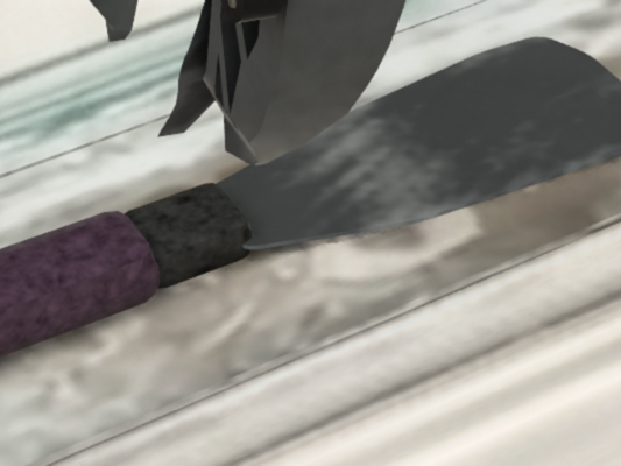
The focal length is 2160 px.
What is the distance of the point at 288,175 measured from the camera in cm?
44.3

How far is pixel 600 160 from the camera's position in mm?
444

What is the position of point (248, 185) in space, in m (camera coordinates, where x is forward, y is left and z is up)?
(0.441, 0.013, 0.010)

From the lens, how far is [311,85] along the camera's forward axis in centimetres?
35.2

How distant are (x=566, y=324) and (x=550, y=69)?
9.4 centimetres

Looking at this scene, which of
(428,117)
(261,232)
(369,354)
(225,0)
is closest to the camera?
(225,0)

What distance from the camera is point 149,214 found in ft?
1.403

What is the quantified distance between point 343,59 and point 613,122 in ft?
0.390

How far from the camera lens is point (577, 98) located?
461 mm

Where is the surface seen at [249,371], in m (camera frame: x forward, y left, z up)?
(0.404, 0.011, -0.026)

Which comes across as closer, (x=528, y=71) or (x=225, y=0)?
(x=225, y=0)

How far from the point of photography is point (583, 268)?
1.323ft

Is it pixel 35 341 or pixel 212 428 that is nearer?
pixel 212 428

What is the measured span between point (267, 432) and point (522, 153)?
0.099 m

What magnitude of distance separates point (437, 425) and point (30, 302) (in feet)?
0.298

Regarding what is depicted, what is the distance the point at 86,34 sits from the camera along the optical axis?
480mm

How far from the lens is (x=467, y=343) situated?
39.2 centimetres

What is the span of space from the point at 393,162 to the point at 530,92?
0.125ft

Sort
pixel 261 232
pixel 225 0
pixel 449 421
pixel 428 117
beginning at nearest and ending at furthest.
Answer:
1. pixel 225 0
2. pixel 449 421
3. pixel 261 232
4. pixel 428 117

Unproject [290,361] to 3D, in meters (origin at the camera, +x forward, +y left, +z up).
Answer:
(0.399, 0.004, -0.024)

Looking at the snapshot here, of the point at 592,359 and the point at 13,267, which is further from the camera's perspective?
the point at 13,267

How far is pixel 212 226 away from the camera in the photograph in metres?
0.424

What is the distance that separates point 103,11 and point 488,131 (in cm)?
8.9
